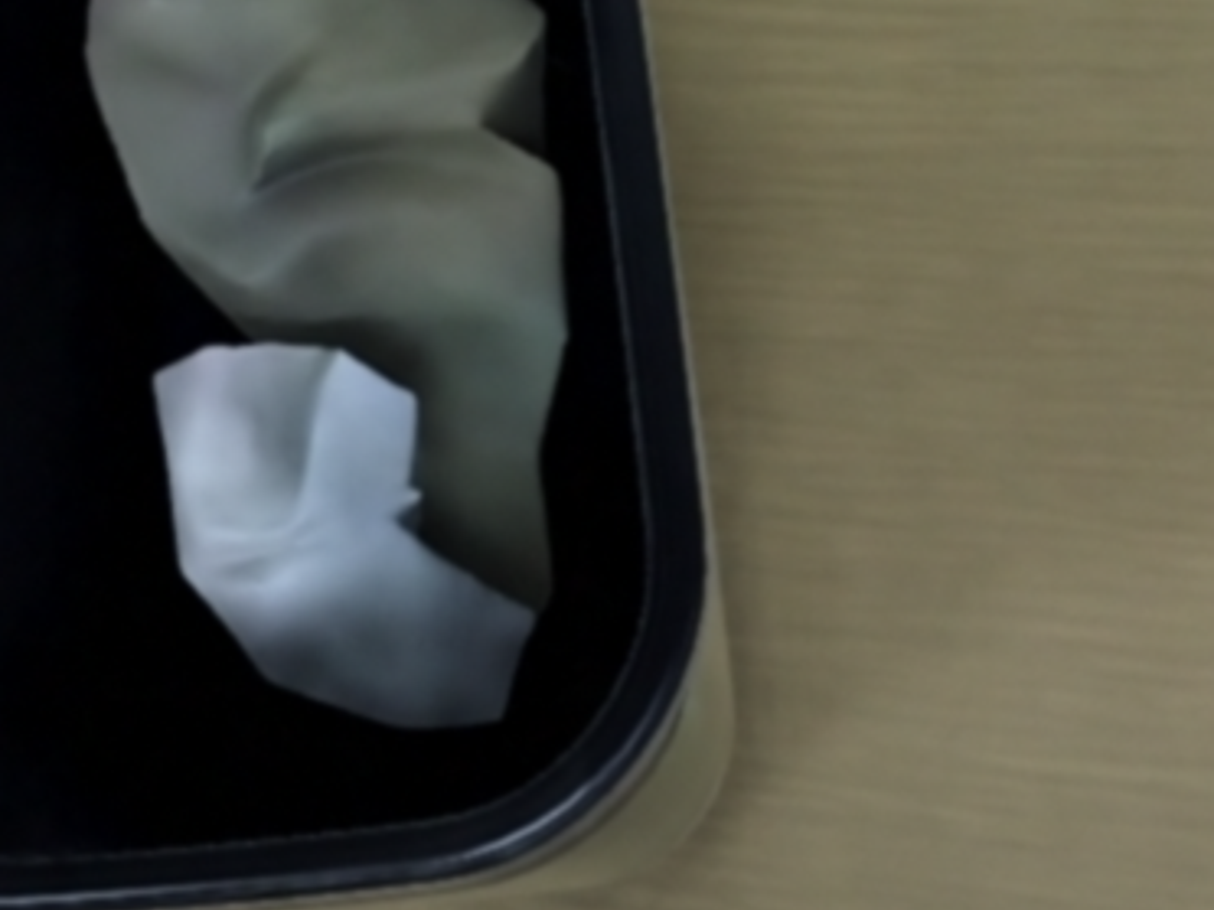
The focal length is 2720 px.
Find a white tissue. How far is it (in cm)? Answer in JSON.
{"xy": [305, 494], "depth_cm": 43.3}
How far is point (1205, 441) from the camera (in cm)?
48.3
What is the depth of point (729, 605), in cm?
49.6
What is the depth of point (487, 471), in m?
0.469
